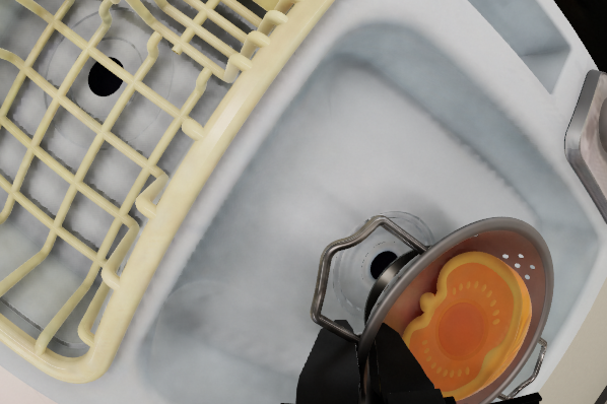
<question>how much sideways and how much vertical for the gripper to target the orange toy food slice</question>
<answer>To line the gripper up with the orange toy food slice, it should move 4.6 centimeters to the right and 1.7 centimeters up.</answer>
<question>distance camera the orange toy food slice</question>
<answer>The distance between the lens and the orange toy food slice is 11.5 centimeters.</answer>
